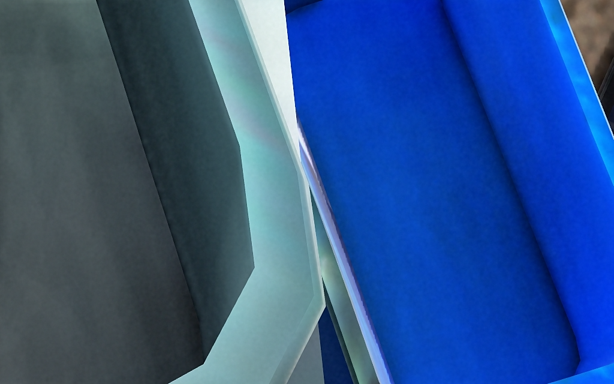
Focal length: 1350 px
| measured depth of the grey-teal crate @ [183, 62] | 17.5 cm |
| pixel [214, 198] distance to camera | 18.3 cm |
| closest to lens, pixel [196, 310] or pixel [485, 11] | pixel [196, 310] |
| pixel [208, 176] range from camera | 18.3 cm |
| spatial distance pixel [389, 104] to the grey-teal crate @ [183, 62] | 18.8 cm |
| more distant of pixel [455, 85] / pixel [165, 6] | pixel [455, 85] |
